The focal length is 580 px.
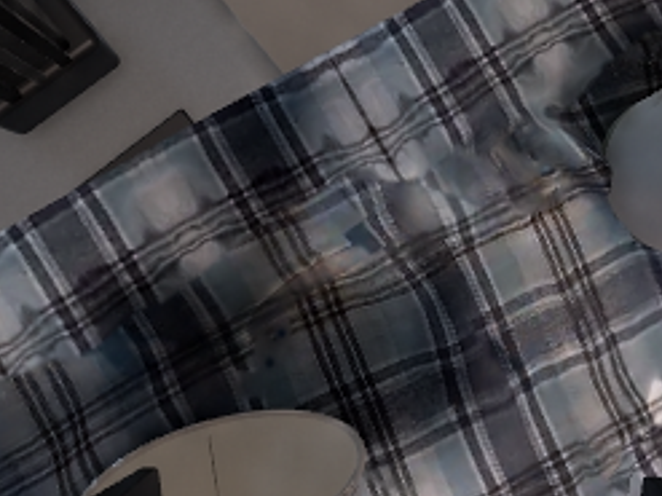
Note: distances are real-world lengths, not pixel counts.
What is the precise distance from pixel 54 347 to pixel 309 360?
97 mm

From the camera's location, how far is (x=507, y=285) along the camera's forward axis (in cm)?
23.8

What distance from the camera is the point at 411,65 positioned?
9.15 inches

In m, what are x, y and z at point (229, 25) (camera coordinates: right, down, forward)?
(-0.133, -0.301, 0.770)

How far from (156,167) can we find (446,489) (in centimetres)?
17.3

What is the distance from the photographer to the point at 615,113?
239mm

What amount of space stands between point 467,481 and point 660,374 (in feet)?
0.308

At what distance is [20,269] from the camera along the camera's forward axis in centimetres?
23.1

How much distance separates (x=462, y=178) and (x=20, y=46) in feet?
1.846

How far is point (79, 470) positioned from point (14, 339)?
2.16 inches

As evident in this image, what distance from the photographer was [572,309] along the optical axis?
23.9 cm

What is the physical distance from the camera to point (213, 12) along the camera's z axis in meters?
0.766

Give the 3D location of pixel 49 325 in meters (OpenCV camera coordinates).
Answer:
(-0.106, 0.028, 0.232)

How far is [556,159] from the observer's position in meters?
0.233

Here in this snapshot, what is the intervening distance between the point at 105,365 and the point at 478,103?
179 millimetres

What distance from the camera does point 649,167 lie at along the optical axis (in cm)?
19.1

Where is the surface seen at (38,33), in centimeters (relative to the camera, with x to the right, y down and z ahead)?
(-29.1, -21.8, 59.4)

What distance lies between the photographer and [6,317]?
0.763ft
